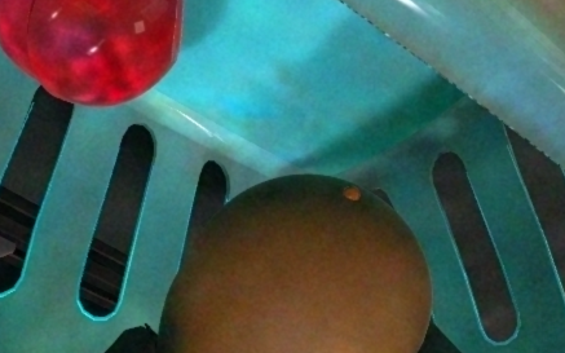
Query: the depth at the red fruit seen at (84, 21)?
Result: about 5.9 inches
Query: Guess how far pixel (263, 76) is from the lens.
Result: about 9.1 inches
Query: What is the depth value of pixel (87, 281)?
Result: about 12.0 inches
